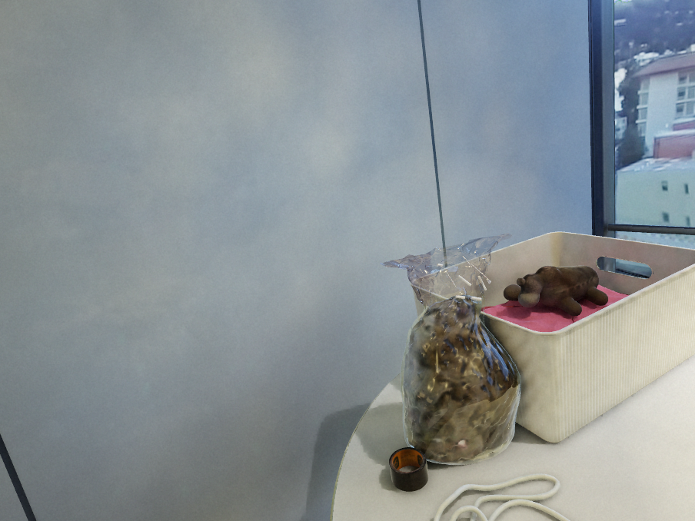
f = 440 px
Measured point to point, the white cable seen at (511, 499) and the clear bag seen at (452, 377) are 14 centimeters apart.
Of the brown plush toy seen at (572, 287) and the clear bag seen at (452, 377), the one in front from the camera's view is the clear bag.
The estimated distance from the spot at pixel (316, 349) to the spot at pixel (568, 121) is 130 centimeters.
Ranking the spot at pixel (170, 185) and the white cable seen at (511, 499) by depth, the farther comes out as the spot at pixel (170, 185).
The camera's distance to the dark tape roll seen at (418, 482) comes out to 53 centimeters.
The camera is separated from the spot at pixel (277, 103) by 82 centimeters.
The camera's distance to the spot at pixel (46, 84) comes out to 59 centimeters.
